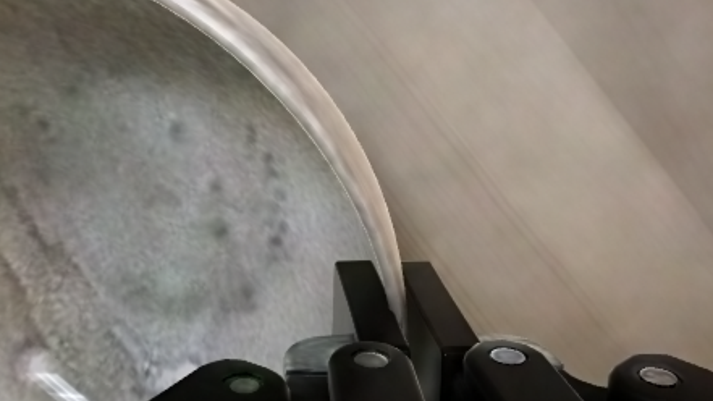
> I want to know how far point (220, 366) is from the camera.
12.3 centimetres
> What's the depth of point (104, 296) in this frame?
22.3 centimetres
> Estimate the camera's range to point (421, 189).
22.7 centimetres
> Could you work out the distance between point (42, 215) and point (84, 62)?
4.7 centimetres
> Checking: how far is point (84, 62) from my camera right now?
19.1 centimetres
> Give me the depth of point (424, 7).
20.3 centimetres
